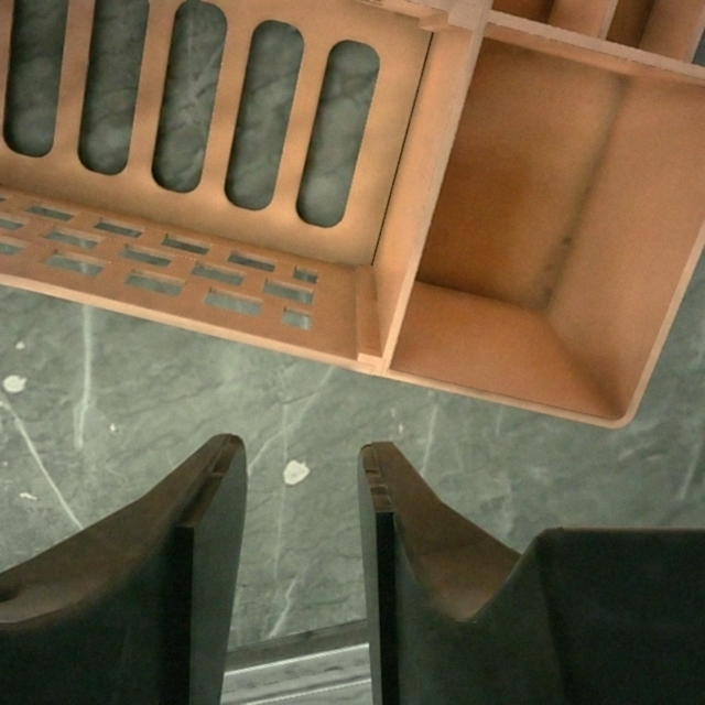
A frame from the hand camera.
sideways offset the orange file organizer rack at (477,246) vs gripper 5.2 cm to the right
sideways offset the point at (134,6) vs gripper 5.6 cm to the left
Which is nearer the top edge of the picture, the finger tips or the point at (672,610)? The finger tips
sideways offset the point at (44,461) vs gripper 10.6 cm to the left
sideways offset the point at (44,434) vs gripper 10.4 cm to the left
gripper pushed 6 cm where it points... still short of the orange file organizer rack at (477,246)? Yes
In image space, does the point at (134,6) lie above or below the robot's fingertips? Above
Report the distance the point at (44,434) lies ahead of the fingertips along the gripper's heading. 9.3 cm
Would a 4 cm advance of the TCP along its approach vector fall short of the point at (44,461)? Yes
